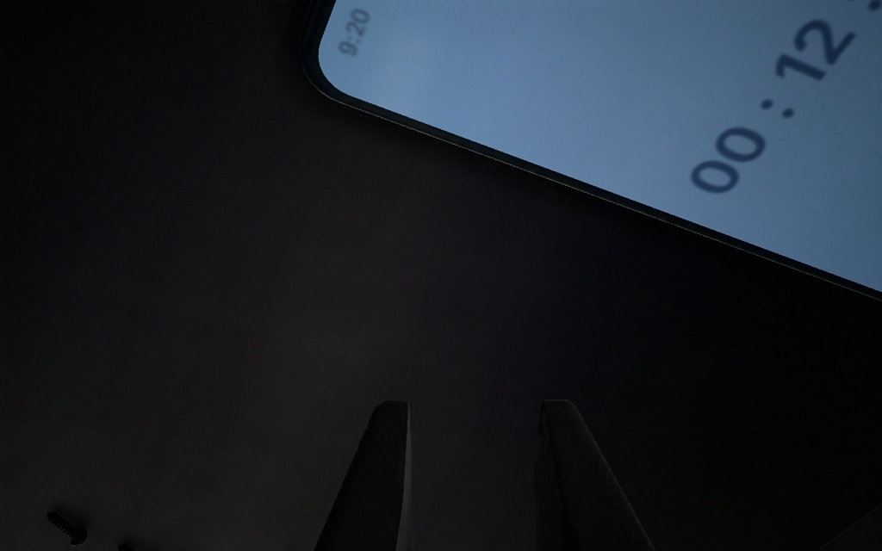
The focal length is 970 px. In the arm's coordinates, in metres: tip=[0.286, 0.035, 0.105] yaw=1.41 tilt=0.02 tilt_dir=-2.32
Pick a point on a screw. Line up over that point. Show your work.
Screw: at (82, 537)
Where the gripper would land: (471, 107)
Offset right in the picture ≈ -0.100 m
Offset up in the picture ≈ -0.142 m
Picture right, in the arm's axes = (cos(yaw), sin(yaw)) = (cos(1.41), sin(1.41)) = (0.160, 0.987)
Picture up, in the arm's axes = (-sin(yaw), cos(yaw)) = (-0.987, 0.160)
Move = offset right × picture right + offset up × picture up = -0.100 × (0.160, 0.987) + (-0.142) × (-0.987, 0.160) = (0.124, -0.121) m
Goal = tip + move = (0.286, 0.035) + (0.124, -0.121) = (0.410, -0.086) m
Length of the move = √(0.124² + (-0.121)²) = 0.173 m
Lined up before the move (within 0.02 m)? 0.173 ≥ 0.02, so no
